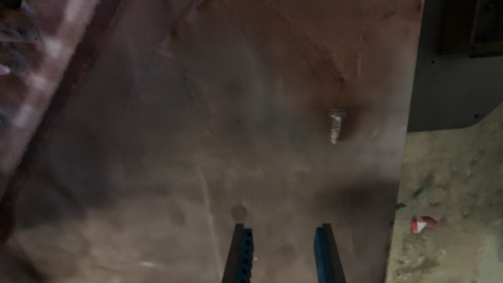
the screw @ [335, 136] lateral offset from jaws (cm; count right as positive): 2.5
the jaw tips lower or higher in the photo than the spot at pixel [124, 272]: higher
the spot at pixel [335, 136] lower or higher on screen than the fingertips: higher
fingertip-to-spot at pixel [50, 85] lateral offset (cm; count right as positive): -9.3
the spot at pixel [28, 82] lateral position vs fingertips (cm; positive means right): -10.0
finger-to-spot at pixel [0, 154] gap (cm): 13.0
